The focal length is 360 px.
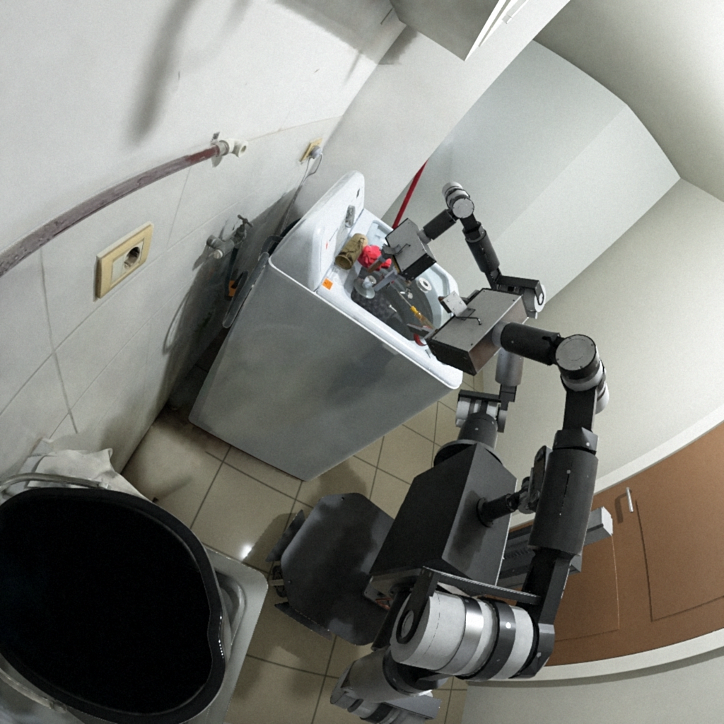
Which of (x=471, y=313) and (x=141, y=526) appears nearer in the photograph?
(x=141, y=526)

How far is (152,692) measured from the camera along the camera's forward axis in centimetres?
27.0

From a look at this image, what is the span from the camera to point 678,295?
4.694 ft

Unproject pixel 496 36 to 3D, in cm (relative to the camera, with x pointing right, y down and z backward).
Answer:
(46.9, -113.3, -80.9)

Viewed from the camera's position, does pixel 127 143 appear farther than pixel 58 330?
No

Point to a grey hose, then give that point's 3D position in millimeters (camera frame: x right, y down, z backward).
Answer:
(230, 315), at (-326, -115, -843)

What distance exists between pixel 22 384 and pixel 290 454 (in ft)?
3.710

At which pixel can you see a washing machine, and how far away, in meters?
(291, 418), 1.214 meters

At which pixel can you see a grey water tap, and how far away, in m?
(237,240), 0.831 m

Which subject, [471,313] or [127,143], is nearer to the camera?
[127,143]

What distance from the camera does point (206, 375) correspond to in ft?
5.198

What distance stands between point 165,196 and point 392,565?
2.730 ft

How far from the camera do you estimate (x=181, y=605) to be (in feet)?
1.486

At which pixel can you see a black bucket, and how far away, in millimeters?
(104, 650), 341 millimeters

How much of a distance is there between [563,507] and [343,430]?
0.944 meters

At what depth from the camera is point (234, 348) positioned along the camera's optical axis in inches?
40.39

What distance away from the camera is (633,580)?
3.128ft

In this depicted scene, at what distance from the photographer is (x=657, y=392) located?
1.352 meters

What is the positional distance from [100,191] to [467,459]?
33.93 inches

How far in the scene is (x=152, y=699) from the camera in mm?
236

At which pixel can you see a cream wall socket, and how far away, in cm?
(117, 270), 43.9 cm

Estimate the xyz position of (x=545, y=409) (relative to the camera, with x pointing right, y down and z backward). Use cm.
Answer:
(118.3, 30.3, -208.1)
